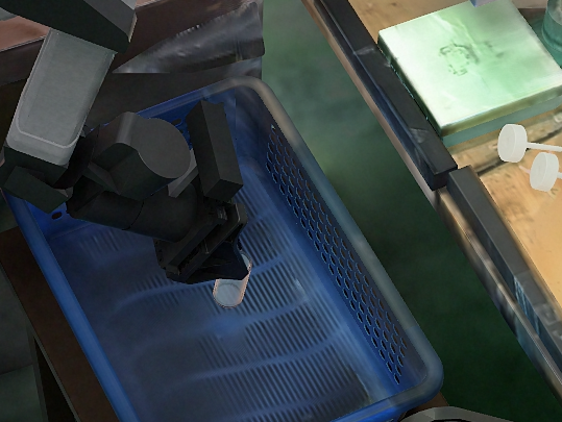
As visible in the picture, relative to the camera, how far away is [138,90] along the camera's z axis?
86.14 inches

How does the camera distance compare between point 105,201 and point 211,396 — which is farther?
point 211,396

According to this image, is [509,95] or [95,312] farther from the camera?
[95,312]

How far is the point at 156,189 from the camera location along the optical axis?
182.7cm

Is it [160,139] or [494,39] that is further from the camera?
[494,39]

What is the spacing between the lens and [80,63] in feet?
5.629

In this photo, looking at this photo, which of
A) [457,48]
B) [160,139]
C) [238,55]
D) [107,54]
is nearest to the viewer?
[107,54]

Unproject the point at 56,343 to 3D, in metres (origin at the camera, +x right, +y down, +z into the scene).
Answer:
(-0.213, 0.126, 2.037)

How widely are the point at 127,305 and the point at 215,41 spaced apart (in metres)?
0.275

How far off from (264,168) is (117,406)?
36.2 centimetres

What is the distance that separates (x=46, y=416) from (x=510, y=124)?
0.685 metres

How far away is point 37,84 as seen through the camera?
5.740 feet

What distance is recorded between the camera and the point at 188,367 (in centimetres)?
201.6

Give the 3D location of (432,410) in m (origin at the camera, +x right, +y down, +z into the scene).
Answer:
(0.099, 0.131, 1.408)

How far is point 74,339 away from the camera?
6.692 ft

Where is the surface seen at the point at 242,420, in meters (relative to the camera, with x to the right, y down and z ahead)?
(-0.036, 0.194, 1.981)

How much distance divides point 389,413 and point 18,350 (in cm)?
71.5

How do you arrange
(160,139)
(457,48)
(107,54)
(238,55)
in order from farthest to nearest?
1. (238,55)
2. (457,48)
3. (160,139)
4. (107,54)

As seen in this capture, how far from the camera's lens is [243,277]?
2.004m

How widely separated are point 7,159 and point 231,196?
195 millimetres

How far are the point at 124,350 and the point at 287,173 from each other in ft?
0.866

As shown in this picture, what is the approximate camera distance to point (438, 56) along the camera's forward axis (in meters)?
1.936

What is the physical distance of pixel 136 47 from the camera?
2136mm
